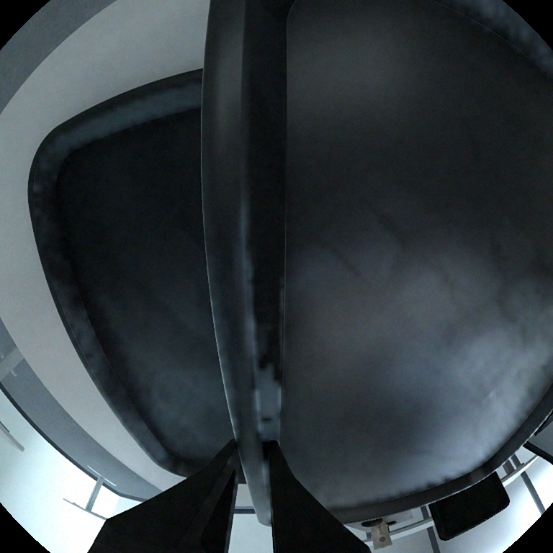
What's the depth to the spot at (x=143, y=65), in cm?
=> 10 cm
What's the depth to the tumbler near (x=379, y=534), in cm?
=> 57 cm
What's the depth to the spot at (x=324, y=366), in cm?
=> 9 cm
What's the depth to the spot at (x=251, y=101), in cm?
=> 4 cm
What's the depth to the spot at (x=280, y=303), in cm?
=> 8 cm
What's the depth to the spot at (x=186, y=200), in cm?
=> 14 cm
